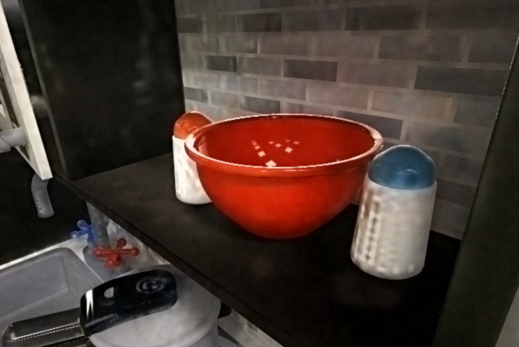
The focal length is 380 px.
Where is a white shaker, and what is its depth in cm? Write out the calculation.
Position in the image: (391, 254)
Endpoints: (383, 278), (406, 144)
Span in the image = sqrt((406 - 383)^2 + (278 - 144)^2) = 136 px
Real span: about 6.2 cm
Depth = focal length * real span / span in the image = 380 * 6.2 / 136 = 17.3 cm
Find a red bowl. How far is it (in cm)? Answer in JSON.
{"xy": [284, 169], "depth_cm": 16.6}
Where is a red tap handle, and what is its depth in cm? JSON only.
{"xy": [109, 263], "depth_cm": 46.9}
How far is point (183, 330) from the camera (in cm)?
32.2
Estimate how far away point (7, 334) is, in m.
0.319
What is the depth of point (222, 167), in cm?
17.6
